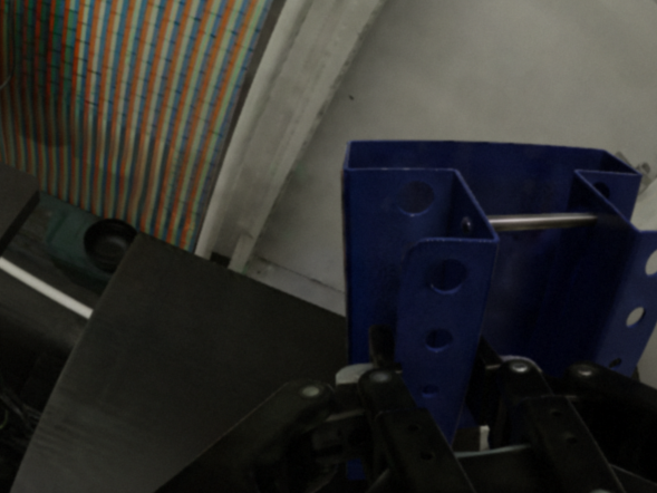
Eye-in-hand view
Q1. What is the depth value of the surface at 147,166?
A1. roughly 105.7 centimeters

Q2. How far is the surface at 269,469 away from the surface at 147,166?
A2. roughly 110.0 centimeters

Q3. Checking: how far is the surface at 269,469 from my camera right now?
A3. roughly 8.4 centimeters

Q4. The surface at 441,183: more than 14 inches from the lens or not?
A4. no

